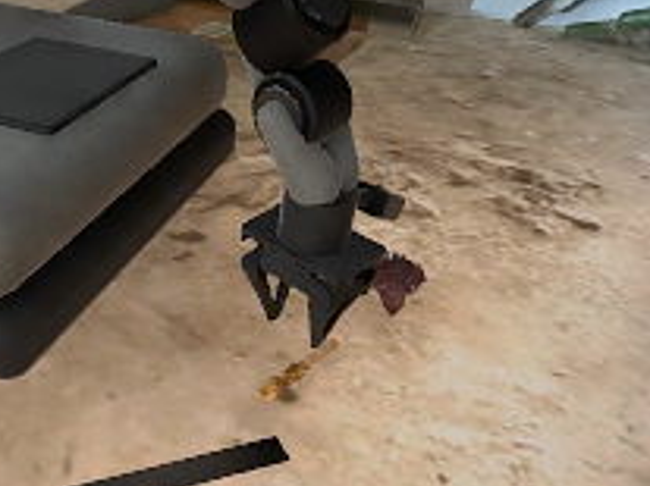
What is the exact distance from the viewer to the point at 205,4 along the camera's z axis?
1.559m

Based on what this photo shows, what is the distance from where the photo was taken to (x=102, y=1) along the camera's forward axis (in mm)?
1474

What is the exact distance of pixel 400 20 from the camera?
1494 millimetres

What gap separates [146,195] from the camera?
2.166 ft

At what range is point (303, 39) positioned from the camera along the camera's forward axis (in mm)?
463

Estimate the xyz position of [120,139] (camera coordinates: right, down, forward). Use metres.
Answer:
(-0.185, -0.090, 0.592)

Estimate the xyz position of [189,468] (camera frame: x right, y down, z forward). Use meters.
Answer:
(-0.112, 0.184, 0.518)

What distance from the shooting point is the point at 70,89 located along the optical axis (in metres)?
0.606

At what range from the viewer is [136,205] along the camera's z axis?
643mm

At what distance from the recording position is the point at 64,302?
52.9cm

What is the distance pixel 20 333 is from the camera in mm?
477

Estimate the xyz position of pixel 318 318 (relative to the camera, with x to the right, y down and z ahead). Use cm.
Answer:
(-1.0, 6.2, 54.1)
